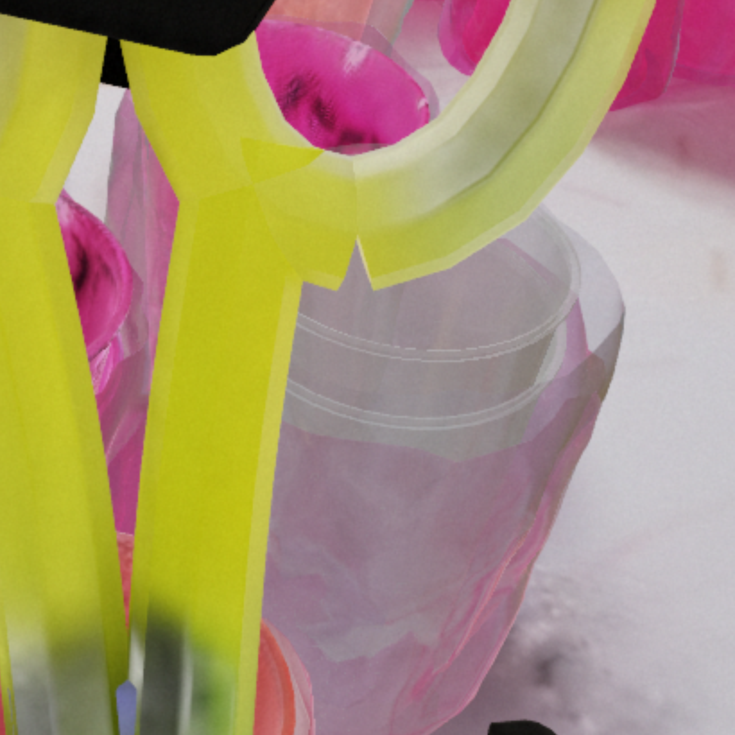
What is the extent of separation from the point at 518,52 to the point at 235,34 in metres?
0.016

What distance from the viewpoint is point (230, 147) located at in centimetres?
10.3

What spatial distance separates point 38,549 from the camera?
106mm

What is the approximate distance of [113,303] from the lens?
1.258 feet

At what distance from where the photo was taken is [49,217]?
106 millimetres

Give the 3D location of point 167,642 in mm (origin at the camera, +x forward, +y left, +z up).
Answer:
(108, 11, -15)

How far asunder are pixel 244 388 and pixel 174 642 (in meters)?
0.015

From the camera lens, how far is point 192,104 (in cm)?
10.2

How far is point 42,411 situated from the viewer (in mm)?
105

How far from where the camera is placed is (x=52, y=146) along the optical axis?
0.103m

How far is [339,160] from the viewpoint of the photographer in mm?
106

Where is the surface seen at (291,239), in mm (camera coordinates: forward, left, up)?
(104, 4, 7)

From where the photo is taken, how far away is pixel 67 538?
107mm

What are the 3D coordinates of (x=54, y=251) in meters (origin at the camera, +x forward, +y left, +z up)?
(0.106, 0.017, 0.006)
